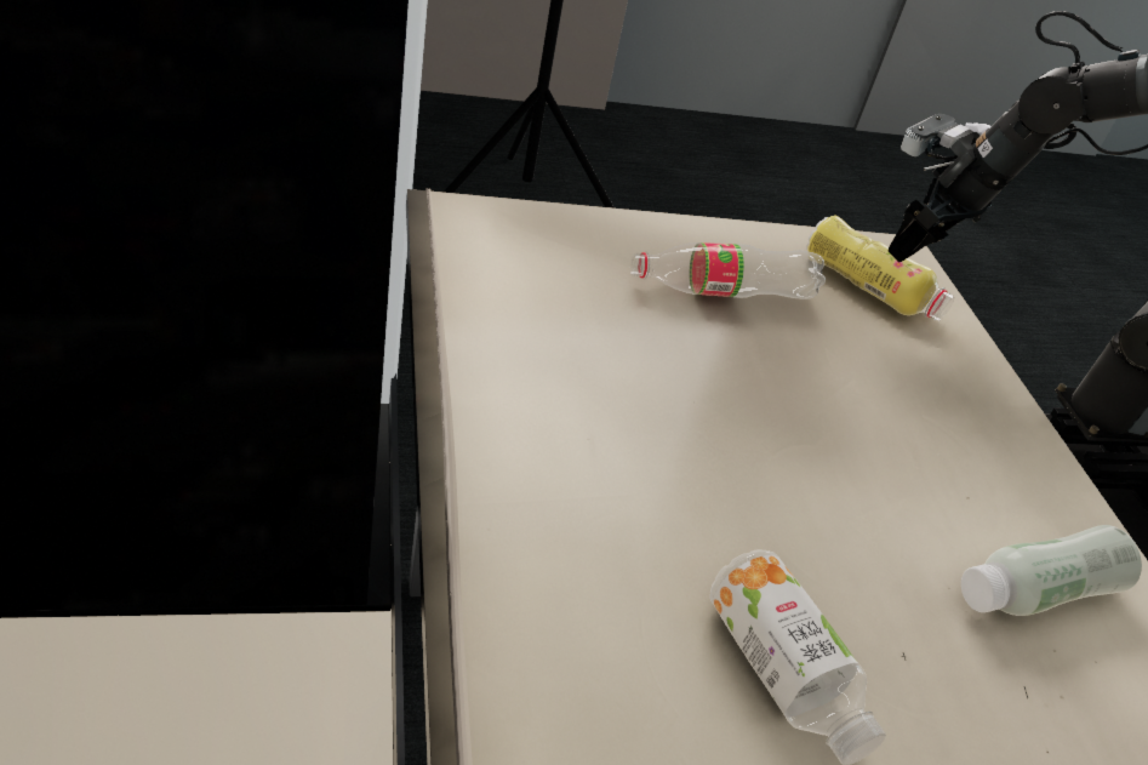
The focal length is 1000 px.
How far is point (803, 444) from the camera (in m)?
1.036
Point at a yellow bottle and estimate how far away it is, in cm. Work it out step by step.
Location: (919, 291)
Endpoints: (812, 232), (949, 309)
Span in the image = √((949 - 812)² + (309 - 232)²) = 157 px
Real span ≈ 19.3 cm
Depth = focal length · real span / span in the image = 1000 · 19.3 / 157 = 122.9 cm
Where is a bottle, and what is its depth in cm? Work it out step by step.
Location: (820, 677)
Endpoints: (734, 558), (848, 729)
Span in the image = √((848 - 734)² + (729 - 558)²) = 206 px
Real span ≈ 15.5 cm
Depth = focal length · real span / span in the image = 1000 · 15.5 / 206 = 75.2 cm
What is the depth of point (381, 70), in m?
1.065
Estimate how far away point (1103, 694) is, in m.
0.864
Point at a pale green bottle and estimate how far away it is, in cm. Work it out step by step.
Location: (1026, 583)
Endpoints: (1057, 538), (1072, 599)
Span in the image = √((1072 - 1057)² + (599 - 538)²) = 63 px
Real span ≈ 5.6 cm
Depth = focal length · real span / span in the image = 1000 · 5.6 / 63 = 88.9 cm
